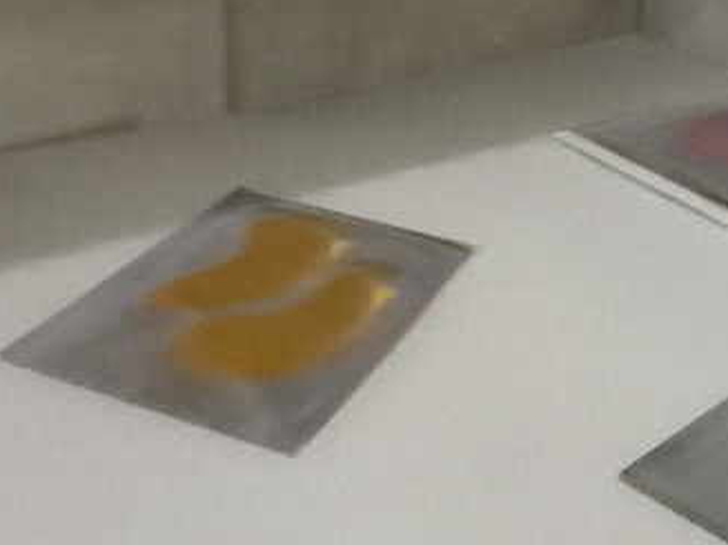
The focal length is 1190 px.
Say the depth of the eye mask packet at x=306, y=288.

31.6 centimeters.

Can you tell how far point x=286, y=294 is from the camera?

31.3 centimeters.

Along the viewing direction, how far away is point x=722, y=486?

24.9 centimeters.

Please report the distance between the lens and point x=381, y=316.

30.6 centimeters.

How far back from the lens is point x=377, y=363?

29.0 centimeters.

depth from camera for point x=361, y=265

32.8 centimeters.

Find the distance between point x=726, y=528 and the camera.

23.9 centimeters.

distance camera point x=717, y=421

27.0 centimeters.

